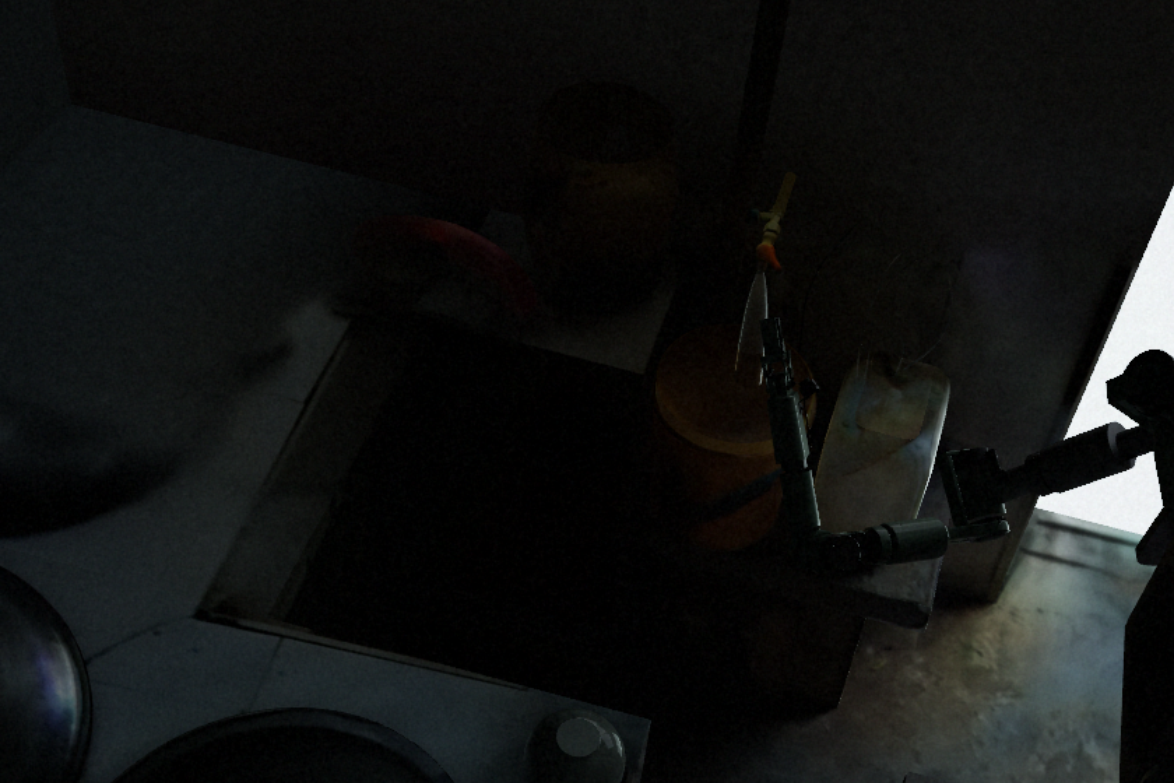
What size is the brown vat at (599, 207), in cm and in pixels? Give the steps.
Real size ≈ 39.7 cm
Edges: (593, 310), (607, 81)
Size in pixels = sqrt((607 - 593)^2 + (310 - 81)^2) = 229 px
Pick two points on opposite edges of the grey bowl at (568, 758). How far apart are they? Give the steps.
Real size ≈ 13.7 cm
Edges: (522, 759), (624, 759)
Size in pixels = 624 - 522 = 102 px
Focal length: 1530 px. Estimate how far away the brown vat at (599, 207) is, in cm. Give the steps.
Distance from the camera = focal length * real size / size in pixels = 1530 * 39.7 / 229 = 265.2 cm
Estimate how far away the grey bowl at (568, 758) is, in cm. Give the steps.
Distance from the camera = focal length * real size / size in pixels = 1530 * 13.7 / 102 = 205.5 cm
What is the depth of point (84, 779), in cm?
199.1
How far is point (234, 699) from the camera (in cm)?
210.2
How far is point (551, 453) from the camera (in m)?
2.839
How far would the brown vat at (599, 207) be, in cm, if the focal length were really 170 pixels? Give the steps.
Distance from the camera = focal length * real size / size in pixels = 170 * 39.7 / 229 = 29.5 cm
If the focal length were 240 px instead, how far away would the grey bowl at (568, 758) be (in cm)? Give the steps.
Distance from the camera = focal length * real size / size in pixels = 240 * 13.7 / 102 = 32.2 cm
